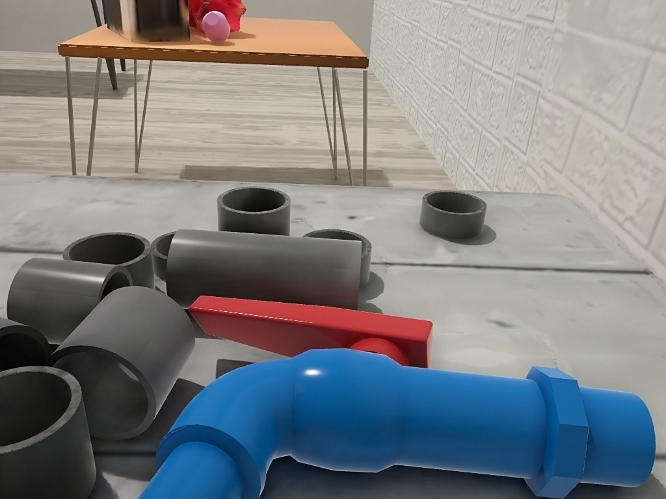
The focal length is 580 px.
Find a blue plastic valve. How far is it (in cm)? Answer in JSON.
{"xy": [323, 414], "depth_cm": 11.5}
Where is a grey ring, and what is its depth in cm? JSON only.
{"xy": [445, 220], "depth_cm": 23.7}
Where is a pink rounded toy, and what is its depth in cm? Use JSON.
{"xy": [217, 30], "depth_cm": 71.1}
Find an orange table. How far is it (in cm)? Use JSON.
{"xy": [249, 41], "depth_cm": 76.6}
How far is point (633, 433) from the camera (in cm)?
11.8
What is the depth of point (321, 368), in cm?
12.0
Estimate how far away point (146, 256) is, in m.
0.18
